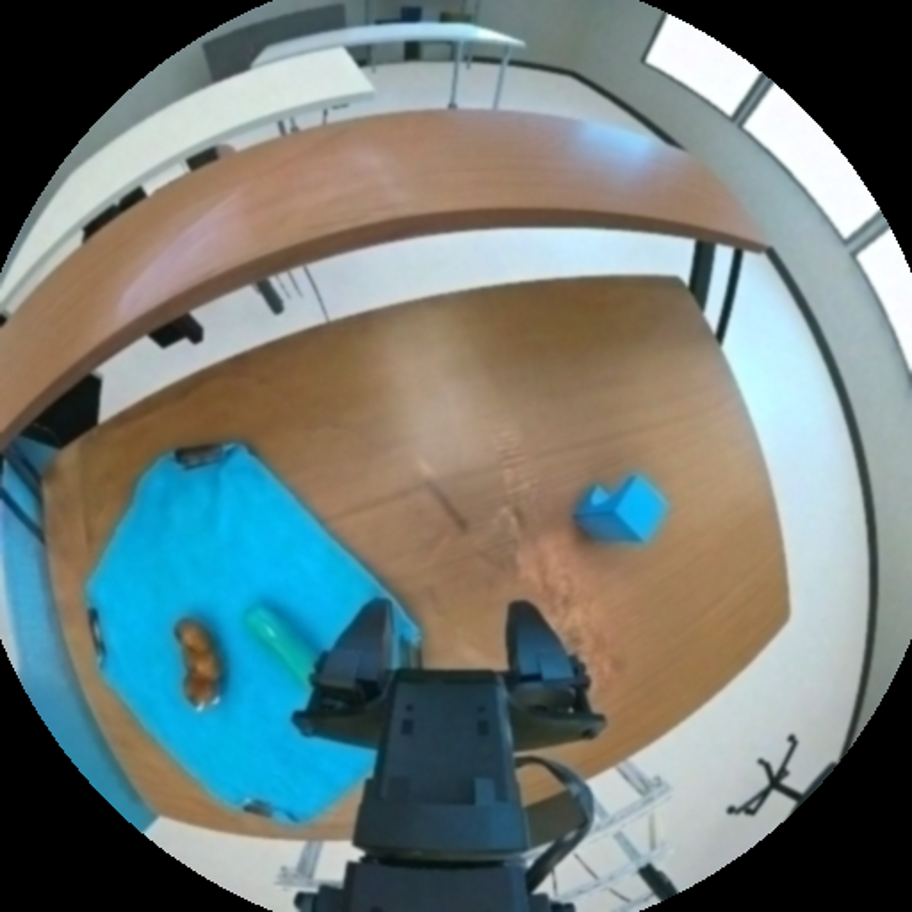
Tell me how the hand must move, in its own frame, to be at the blue arch block seen at column 601, row 521. Roughly is fine.
9 centimeters right, 1 centimeter up and 6 centimeters forward
If the gripper were to line up with the green toy cucumber seen at column 300, row 659, would it shift left or right?
left
What's the left-right and up-down distance between where the gripper is pointing and the spot at column 663, row 631? Roughly is fine.
18 centimeters right and 9 centimeters down
how should the end effector move to reach the spot at column 554, row 439, relative to itself
Roughly is fine.
8 centimeters right, 5 centimeters up and 12 centimeters forward
Is the spot at column 556, row 291 left or right of the robot hand?
right
Is the spot at column 556, row 291 still farther away than 40 centimeters along the line the tool tip is pointing? True or false?
false
Which vertical adjustment, up or down in the camera picture, aims the jaws straight at the green toy cucumber seen at column 300, row 659?
down
